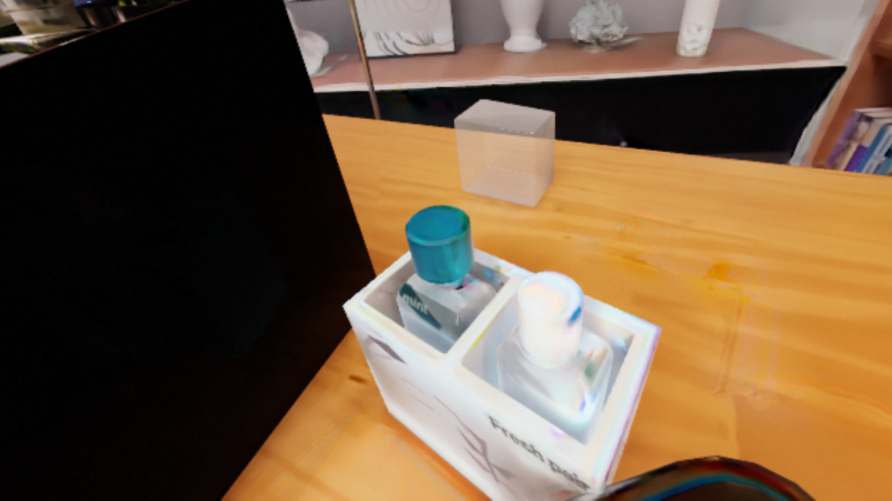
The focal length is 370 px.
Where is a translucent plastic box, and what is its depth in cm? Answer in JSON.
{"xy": [490, 134], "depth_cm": 36.4}
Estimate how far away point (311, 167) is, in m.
0.22
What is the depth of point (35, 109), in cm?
11.2
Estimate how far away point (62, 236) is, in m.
0.12
